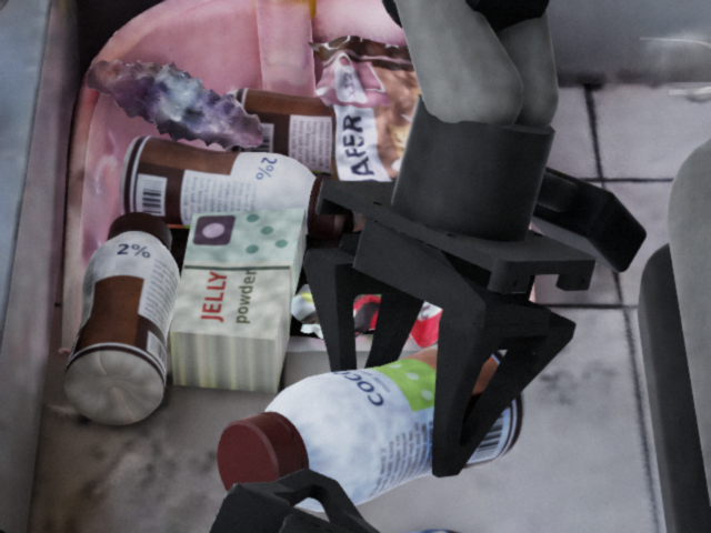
### Okay, the small carton at (221, 258) versus the surface at (306, 490): which one's closer to the camera?
the surface at (306, 490)

### What's the distance from my viewpoint to the surface at (277, 182)? (in metres)
approximately 1.41 metres

### i need the depth for the white brown bottle at (122, 273)
(in metres)
approximately 1.34 metres

### What's the camera's distance to the surface at (300, 142)? (in metres)
approximately 1.46 metres

### Is distance camera to the surface at (113, 154) smaller than 0.7 metres?
no

### how far is it the surface at (113, 154) to the small carton at (221, 258)
(in metres)
approximately 0.14 metres

### Estimate how far from the lens the surface at (148, 119) is. (in metres)
approximately 1.43 metres

### How far is the surface at (672, 413) from where the picture was taken? (in metres)
approximately 1.18 metres

